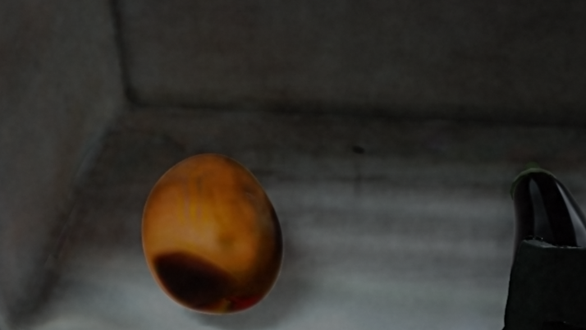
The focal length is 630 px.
how wide the oval produce is?
A) 6.9 centimeters
B) 14.5 centimeters
Answer: A) 6.9 centimeters
camera to the oval produce distance pls
A) 29.9 centimeters
B) 55.6 centimeters
Answer: A) 29.9 centimeters
